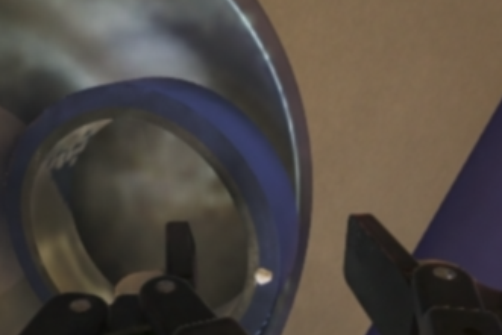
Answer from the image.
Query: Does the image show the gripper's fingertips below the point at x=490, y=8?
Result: yep
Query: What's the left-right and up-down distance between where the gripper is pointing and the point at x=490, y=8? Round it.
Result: 16 centimetres right, 6 centimetres up
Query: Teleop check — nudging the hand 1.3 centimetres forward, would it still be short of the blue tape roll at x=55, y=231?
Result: yep
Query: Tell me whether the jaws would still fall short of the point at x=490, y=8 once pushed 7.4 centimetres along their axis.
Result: yep
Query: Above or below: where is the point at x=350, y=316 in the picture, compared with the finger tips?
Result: below
